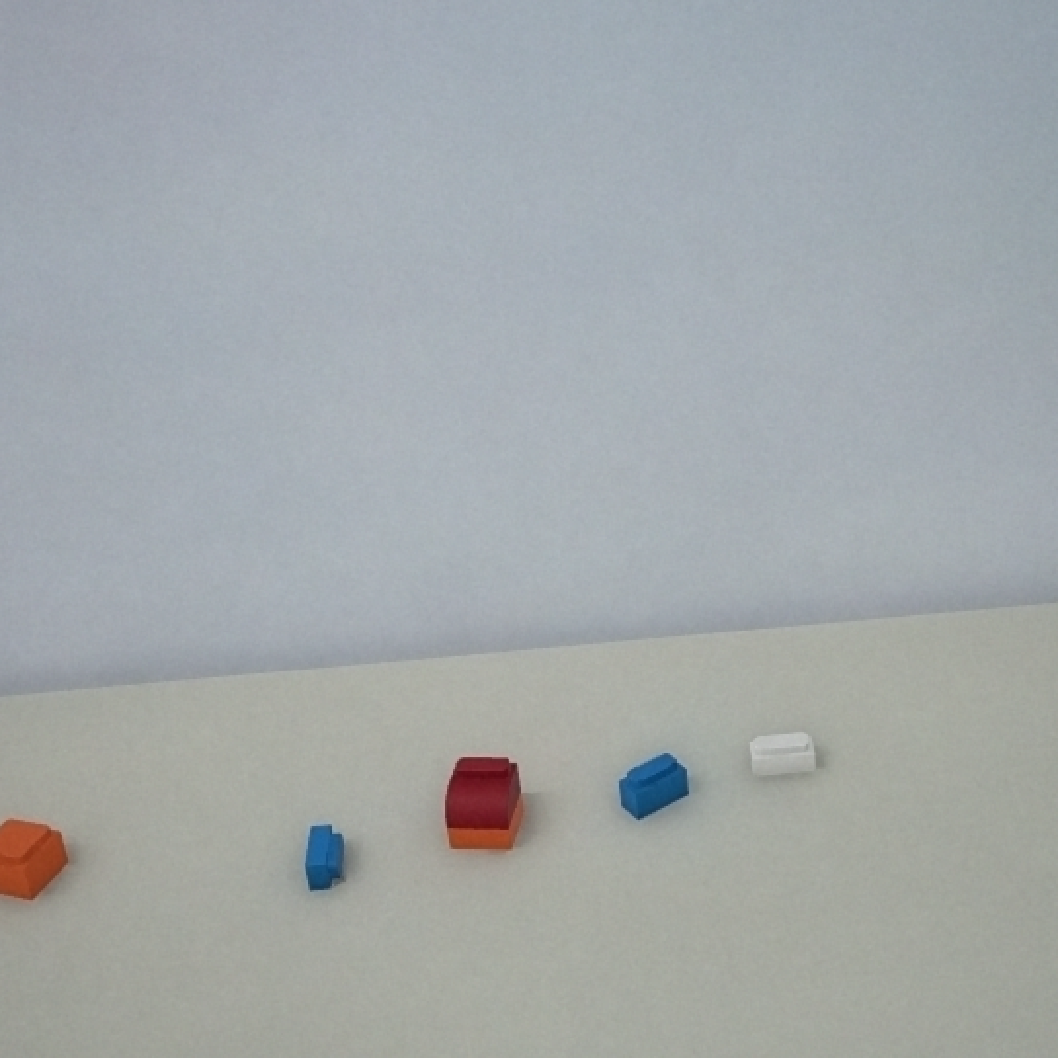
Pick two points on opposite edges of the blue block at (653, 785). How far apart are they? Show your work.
Physical size ≈ 3.6 cm
Edge pixels: (620, 802), (686, 769)
Size in the image = √((686 - 620)² + (802 - 769)²) = 74 px
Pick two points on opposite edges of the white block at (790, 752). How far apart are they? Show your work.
Physical size ≈ 3.2 cm
Edge pixels: (749, 756), (813, 751)
Size in the image = √((813 - 749)² + (756 - 751)²) = 64 px
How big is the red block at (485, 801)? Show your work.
Physical size ≈ 4.4 cm
Edge pixels: (485, 757), (485, 849)
Size in the image = 849 - 757 = 92 px
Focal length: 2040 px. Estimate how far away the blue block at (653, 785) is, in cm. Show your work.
Distance = focal length · physical size / size in the image = 2040 · 3.6 / 74 = 99.2 cm
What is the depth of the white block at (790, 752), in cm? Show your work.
Distance = focal length · physical size / size in the image = 2040 · 3.2 / 64 = 102.0 cm
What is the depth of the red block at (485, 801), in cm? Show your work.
Distance = focal length · physical size / size in the image = 2040 · 4.4 / 92 = 97.6 cm
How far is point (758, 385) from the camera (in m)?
1.076
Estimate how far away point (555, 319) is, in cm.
105.7
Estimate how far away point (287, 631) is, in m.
1.144
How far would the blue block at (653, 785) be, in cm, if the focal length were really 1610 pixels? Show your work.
Distance = focal length · physical size / size in the image = 1610 · 3.6 / 74 = 78.3 cm
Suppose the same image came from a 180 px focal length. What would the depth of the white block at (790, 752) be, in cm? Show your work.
Distance = focal length · physical size / size in the image = 180 · 3.2 / 64 = 9.0 cm
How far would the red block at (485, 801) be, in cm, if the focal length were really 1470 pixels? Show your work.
Distance = focal length · physical size / size in the image = 1470 · 4.4 / 92 = 70.3 cm
